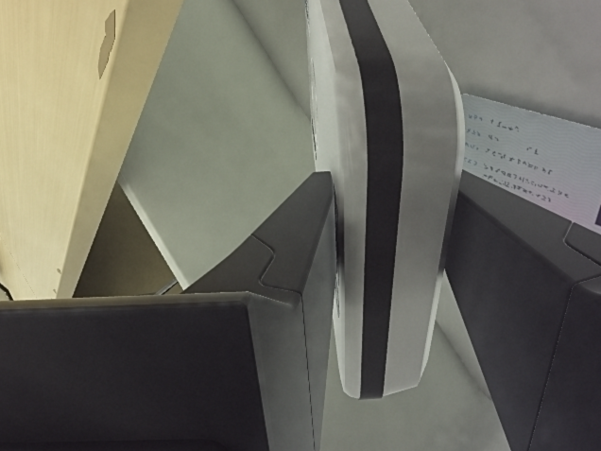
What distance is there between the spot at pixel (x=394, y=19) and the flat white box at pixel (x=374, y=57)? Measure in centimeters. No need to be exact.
about 2 cm
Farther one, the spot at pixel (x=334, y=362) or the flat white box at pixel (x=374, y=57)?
the spot at pixel (x=334, y=362)
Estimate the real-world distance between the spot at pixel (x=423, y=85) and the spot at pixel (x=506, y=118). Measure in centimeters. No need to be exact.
about 14 cm
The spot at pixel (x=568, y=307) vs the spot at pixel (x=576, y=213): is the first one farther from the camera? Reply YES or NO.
NO
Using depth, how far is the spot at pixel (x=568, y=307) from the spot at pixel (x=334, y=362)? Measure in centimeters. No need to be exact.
about 20 cm
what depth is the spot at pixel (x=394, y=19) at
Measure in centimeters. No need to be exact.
about 9 cm
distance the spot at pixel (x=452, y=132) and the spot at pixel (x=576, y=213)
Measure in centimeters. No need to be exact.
about 14 cm
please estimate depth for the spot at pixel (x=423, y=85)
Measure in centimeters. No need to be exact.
about 8 cm
